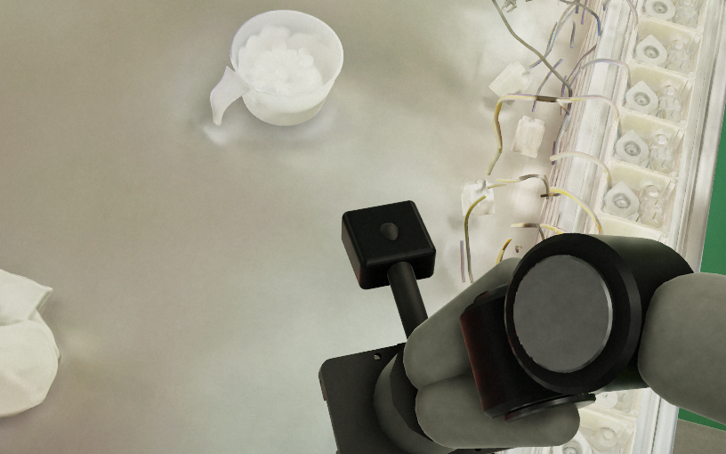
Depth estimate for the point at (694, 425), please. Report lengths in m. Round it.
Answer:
1.68 m.
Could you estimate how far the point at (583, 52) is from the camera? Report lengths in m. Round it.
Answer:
1.16 m.
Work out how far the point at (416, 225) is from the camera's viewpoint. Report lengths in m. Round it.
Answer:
0.67 m.
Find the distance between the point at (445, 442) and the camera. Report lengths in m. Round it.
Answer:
0.59 m.
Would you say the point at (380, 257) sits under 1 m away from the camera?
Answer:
Yes.
